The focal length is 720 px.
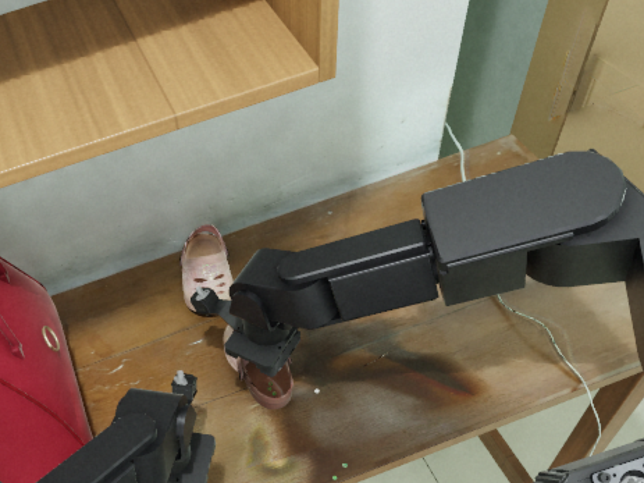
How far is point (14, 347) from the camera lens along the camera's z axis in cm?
75.3

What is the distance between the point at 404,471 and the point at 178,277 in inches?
39.45

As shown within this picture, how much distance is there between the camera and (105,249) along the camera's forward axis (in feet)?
3.710

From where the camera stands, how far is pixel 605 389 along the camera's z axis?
1211 millimetres

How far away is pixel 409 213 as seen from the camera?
122.4 centimetres

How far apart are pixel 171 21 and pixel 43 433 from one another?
1.570 ft

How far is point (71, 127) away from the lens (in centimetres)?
68.2

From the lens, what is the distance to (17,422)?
742 millimetres

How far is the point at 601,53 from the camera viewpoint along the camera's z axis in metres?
1.617

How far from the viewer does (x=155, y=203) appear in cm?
111.7

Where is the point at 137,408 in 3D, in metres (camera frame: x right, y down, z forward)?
(-0.183, 0.165, 0.684)

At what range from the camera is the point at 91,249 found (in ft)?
3.665

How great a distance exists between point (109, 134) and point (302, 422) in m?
0.477

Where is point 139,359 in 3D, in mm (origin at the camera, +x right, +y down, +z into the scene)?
(-267, 172, 1019)

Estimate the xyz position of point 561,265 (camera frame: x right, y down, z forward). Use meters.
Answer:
(0.218, 0.028, 0.744)
